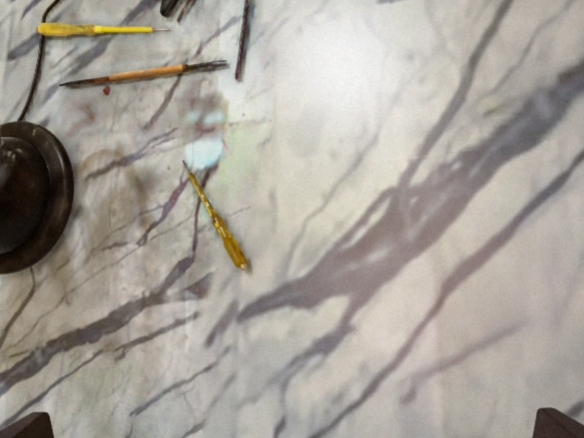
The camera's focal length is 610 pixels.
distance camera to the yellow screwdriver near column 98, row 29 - 89.1 cm
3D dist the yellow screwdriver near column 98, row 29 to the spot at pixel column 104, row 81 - 8.1 cm
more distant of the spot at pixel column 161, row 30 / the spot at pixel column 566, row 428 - The spot at pixel column 161, row 30
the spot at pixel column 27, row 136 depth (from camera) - 90.1 cm
